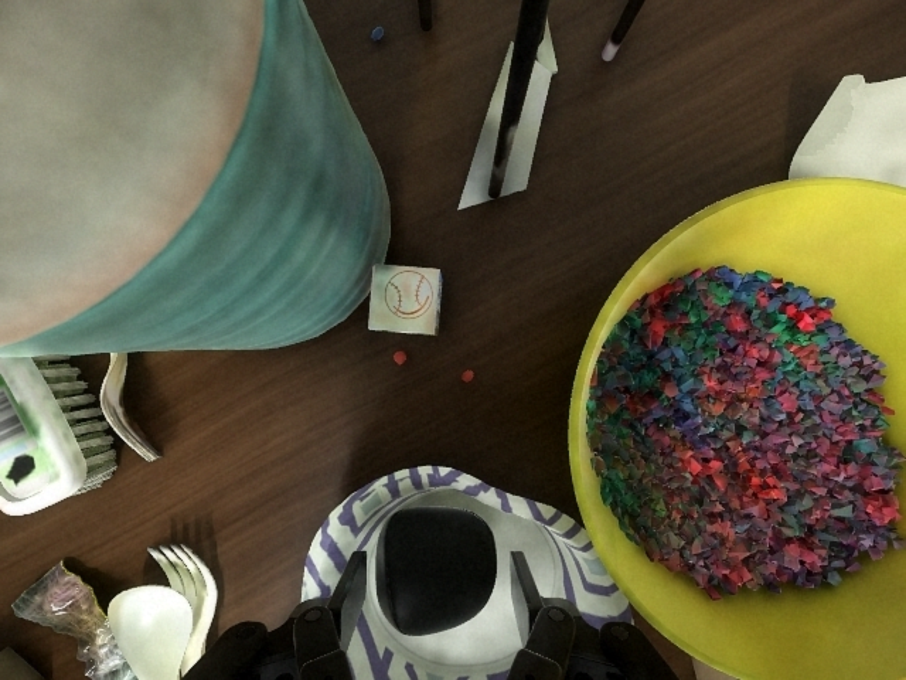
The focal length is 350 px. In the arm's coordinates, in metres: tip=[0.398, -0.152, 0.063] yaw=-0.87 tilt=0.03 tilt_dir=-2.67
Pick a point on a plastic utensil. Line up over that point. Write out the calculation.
Plastic utensil: pixel (205, 592)
Where the gripper would land: (440, 542)
Error right in the image: about -0.124 m
Error up in the image: about -0.028 m
Image right, in the arm's axes = (cos(yaw), sin(yaw)) = (cos(-0.87), sin(-0.87)) = (0.645, -0.764)
Image up, in the arm's axes = (-sin(yaw), cos(yaw)) = (0.764, 0.645)
Move = error right * image right + error up * image up = -0.124 * (0.645, -0.764) + (-0.028) * (0.764, 0.645) = (-0.101, 0.077) m
New position = tip + move = (0.398, -0.152) + (-0.101, 0.077) = (0.297, -0.075) m
Distance to move = sqrt((-0.101)^2 + 0.077^2) = 0.127 m
Lined up already (within 0.02 m)? 0.127 >= 0.02, so no
